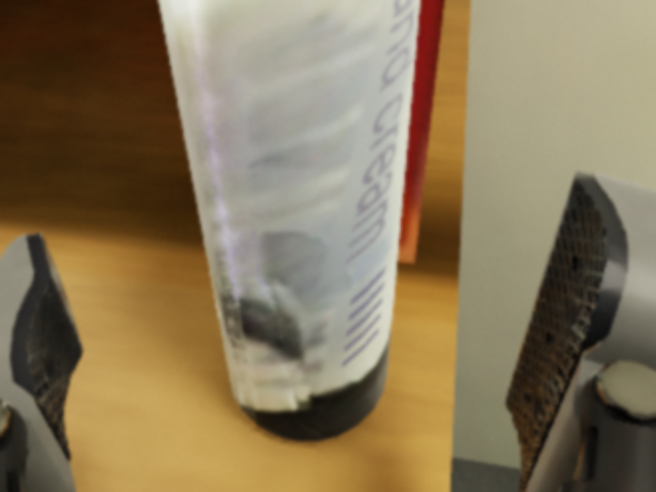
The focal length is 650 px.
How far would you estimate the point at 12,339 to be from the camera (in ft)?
0.324

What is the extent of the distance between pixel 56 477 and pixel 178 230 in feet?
0.653

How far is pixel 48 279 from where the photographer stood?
107 millimetres

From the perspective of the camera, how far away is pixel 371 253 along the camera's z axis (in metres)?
0.160

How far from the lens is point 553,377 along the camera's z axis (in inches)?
4.30

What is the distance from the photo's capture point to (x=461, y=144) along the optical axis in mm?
328

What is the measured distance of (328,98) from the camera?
0.402 feet

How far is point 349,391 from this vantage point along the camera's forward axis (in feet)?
0.643

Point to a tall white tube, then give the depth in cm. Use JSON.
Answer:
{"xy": [326, 78], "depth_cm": 12.0}

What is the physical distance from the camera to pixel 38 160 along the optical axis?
32.2cm

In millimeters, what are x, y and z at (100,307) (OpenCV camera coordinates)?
(-89, 24, 253)

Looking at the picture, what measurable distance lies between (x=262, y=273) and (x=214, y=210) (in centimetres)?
1.9

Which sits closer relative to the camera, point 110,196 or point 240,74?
point 240,74

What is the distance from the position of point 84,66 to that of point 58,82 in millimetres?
21

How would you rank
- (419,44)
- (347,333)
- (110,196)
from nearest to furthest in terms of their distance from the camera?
(347,333) < (419,44) < (110,196)

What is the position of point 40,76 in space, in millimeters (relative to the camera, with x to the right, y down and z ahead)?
(-172, -101, 381)

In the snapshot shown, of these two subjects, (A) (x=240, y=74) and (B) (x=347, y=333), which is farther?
(B) (x=347, y=333)

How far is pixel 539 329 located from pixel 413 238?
0.145 m
